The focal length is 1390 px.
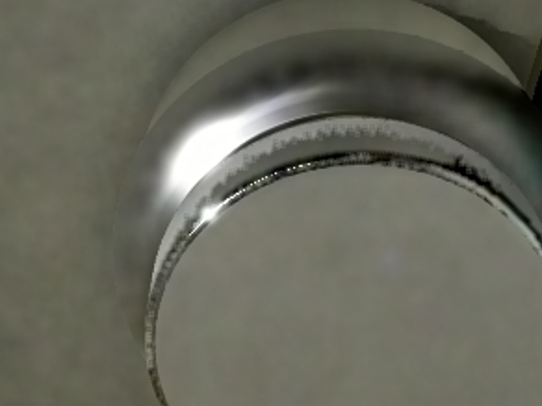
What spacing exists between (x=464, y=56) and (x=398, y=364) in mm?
49

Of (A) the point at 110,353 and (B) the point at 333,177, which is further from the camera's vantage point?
(A) the point at 110,353

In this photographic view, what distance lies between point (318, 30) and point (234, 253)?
0.133 feet

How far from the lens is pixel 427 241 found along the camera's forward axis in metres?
0.20

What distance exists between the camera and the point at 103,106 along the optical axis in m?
0.26

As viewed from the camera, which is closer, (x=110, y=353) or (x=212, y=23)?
(x=212, y=23)

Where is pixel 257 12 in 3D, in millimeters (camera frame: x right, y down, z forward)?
(-2, -33, 243)

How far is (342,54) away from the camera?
0.21 meters

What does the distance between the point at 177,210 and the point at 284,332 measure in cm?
2.7

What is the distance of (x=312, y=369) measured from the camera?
0.685 feet

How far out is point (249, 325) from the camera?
8.09 inches

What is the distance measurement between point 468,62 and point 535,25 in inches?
1.60

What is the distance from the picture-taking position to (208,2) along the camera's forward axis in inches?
9.86

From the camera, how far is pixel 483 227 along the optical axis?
0.650 feet

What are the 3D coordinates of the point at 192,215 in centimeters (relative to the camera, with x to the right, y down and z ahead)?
(-1.1, 0.2, 20.1)

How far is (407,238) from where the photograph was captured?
19.9 centimetres
